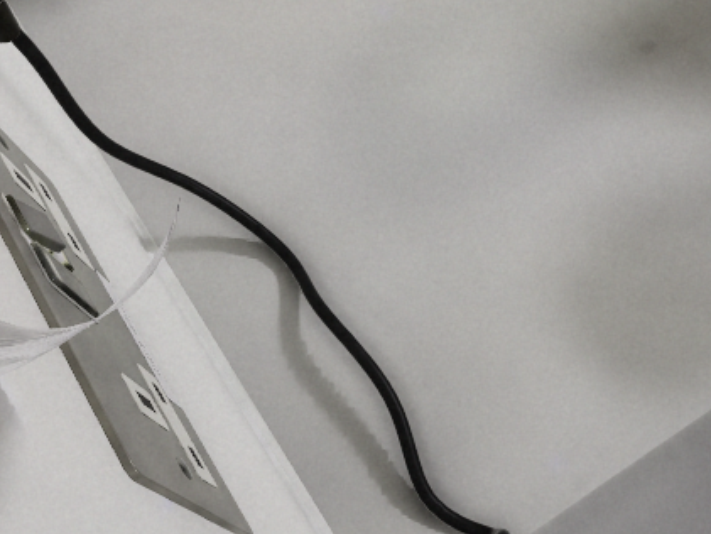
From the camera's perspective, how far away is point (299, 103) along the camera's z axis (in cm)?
53.2

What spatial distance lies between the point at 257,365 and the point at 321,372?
33mm

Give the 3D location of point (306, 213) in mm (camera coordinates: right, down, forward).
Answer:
(-25, -28, 503)

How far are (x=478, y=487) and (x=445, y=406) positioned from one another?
0.134 feet

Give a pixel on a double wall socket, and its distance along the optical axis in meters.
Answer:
[22, 220], 0.240 meters

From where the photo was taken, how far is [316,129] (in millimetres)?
523

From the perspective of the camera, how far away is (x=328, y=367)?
0.465 meters

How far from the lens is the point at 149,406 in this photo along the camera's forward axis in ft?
0.807

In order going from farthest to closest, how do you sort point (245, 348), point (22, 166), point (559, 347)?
point (245, 348) > point (559, 347) > point (22, 166)

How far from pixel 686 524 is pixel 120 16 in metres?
0.500

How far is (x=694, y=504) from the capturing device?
16.8 cm

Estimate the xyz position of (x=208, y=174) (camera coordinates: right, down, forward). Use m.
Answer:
(-0.079, -0.049, 0.524)

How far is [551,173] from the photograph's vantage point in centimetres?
48.6

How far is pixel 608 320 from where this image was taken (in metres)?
0.449

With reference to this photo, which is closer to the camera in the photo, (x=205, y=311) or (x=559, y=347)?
(x=559, y=347)

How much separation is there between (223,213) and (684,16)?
266 millimetres

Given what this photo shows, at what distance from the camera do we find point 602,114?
1.623 feet

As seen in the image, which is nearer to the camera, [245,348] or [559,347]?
[559,347]
